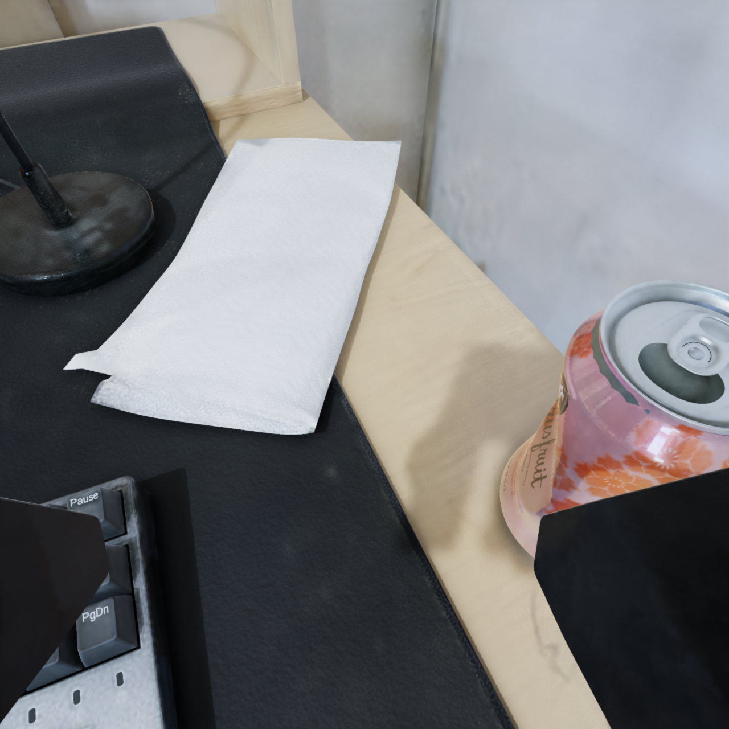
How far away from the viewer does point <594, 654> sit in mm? 62 mm
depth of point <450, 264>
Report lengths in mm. 338 mm
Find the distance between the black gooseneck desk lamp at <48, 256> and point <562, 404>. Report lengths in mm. 323 mm
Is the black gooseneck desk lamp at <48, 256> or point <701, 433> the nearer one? point <701, 433>
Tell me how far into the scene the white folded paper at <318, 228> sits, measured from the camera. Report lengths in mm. 348 mm
